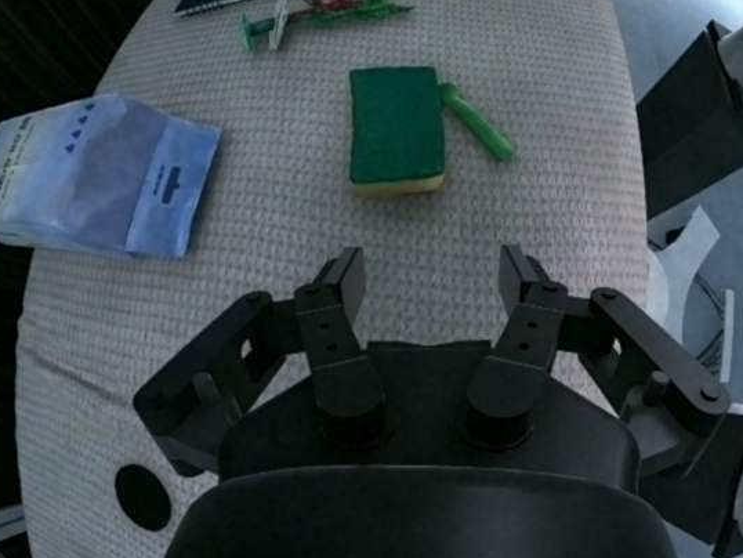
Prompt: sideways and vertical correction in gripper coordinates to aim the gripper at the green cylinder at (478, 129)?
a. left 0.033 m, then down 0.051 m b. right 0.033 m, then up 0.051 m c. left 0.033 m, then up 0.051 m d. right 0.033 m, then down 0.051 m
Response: b

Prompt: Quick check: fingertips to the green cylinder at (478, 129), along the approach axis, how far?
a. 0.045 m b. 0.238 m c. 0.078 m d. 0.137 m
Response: d

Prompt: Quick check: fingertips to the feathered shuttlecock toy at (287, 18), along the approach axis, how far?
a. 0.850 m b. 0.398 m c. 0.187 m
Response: c

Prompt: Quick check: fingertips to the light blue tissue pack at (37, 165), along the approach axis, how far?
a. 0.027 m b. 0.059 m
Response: a

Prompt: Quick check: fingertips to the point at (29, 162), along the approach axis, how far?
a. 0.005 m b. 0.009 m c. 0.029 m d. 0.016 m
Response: c

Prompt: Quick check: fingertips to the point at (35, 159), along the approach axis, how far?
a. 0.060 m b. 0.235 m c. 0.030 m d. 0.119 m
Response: c

